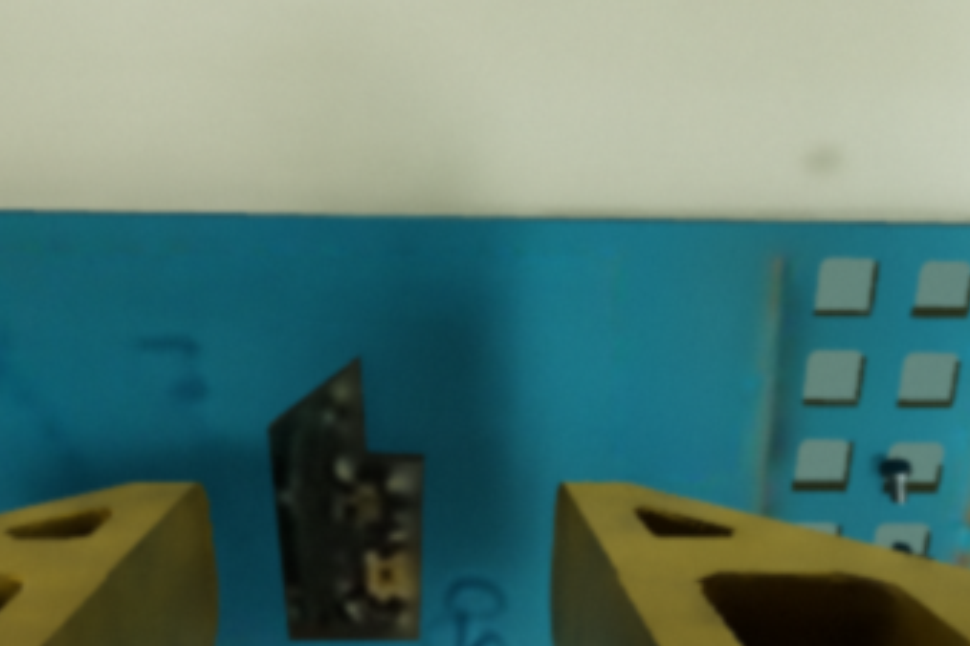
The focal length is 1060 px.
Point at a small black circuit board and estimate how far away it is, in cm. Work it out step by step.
Pixel: (377, 526)
Endpoints: (275, 509), (421, 494)
Size in the image = sqrt((421 - 275)**2 + (509 - 494)**2) = 147 px
Physical size ~ 1.3 cm
Depth = focal length * physical size / size in the image = 1060 * 1.3 / 147 = 9.4 cm
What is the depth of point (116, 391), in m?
0.095
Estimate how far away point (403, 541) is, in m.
0.097
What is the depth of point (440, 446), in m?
0.097
